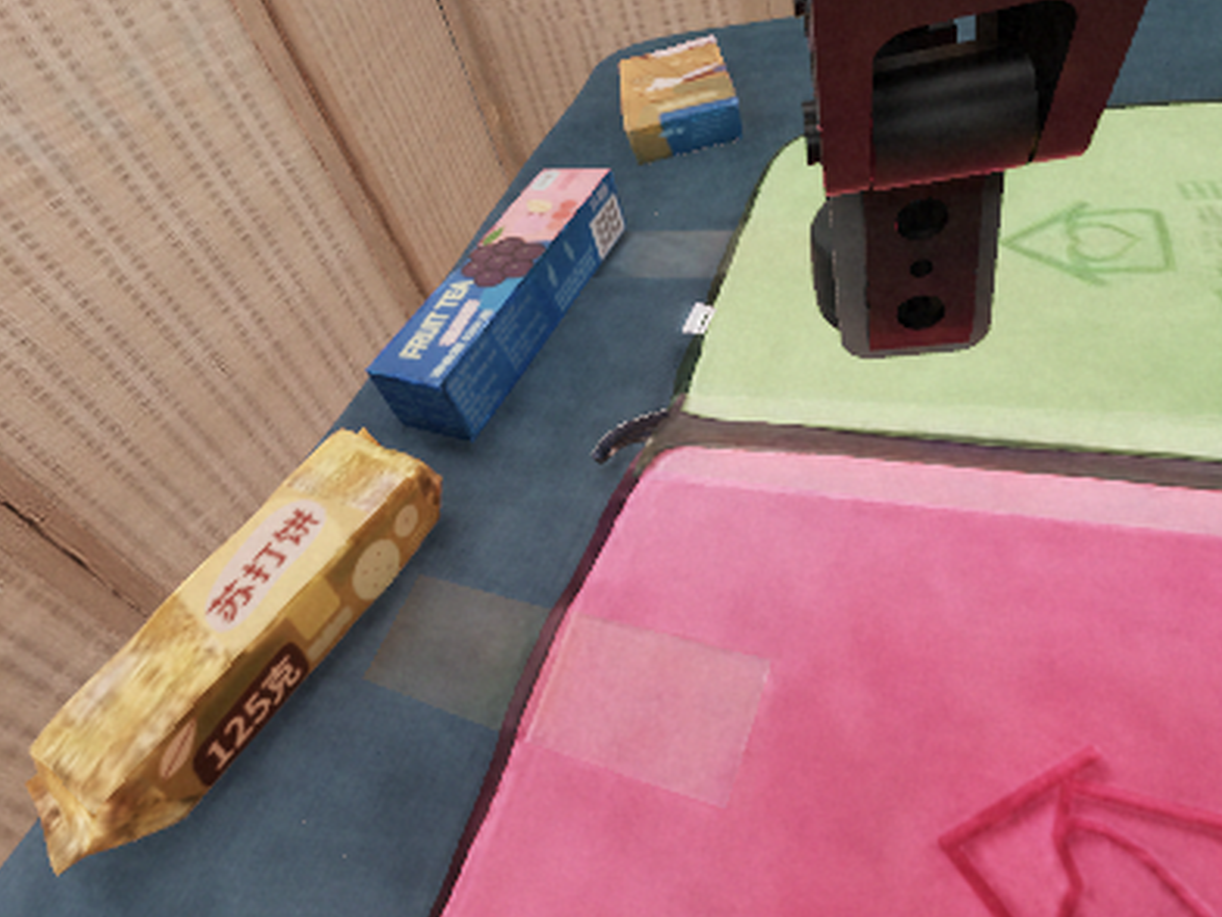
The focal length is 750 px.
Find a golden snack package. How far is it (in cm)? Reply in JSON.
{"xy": [85, 762], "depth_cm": 27.3}
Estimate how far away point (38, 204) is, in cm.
67.6
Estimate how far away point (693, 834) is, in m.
0.24
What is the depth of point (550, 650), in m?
0.30
